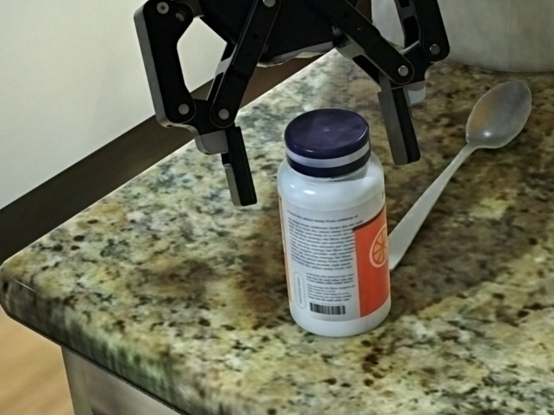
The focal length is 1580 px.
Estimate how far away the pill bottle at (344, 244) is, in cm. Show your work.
True span ≈ 5.0 cm
Opposite edges: (283, 249), (387, 241)
Span in pixels = √((387 - 283)² + (249 - 241)²) = 104 px
Depth = focal length × true span / span in pixels = 1580 × 5.0 / 104 = 76.0 cm
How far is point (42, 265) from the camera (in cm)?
84.7
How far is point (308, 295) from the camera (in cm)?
76.2
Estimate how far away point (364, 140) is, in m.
0.726
